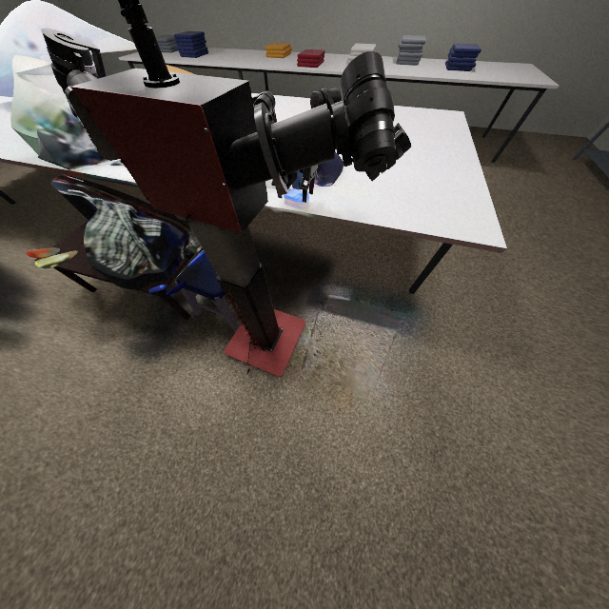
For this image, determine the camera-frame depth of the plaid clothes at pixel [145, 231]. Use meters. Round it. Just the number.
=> 1.31
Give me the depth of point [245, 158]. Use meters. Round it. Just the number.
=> 0.43
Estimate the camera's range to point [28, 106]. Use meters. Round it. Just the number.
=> 1.28
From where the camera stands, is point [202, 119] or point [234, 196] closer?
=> point [202, 119]
